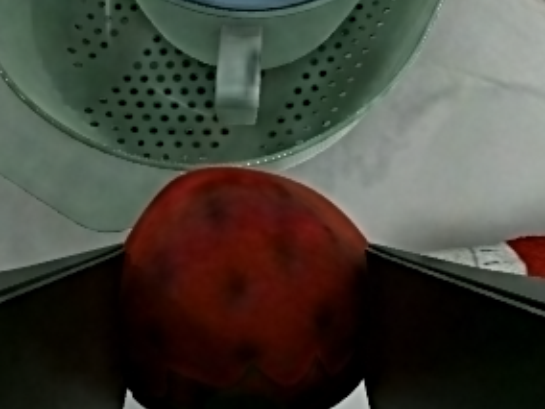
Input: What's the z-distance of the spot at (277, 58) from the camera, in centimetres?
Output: approximately 25.8 cm
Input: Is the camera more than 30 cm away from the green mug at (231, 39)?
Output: no
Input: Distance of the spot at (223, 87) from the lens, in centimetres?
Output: approximately 20.5 cm
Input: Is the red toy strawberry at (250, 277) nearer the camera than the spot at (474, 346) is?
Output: no
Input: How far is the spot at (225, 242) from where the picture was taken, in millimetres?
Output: approximately 80 mm
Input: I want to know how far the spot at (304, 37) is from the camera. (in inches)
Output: approximately 9.3 in
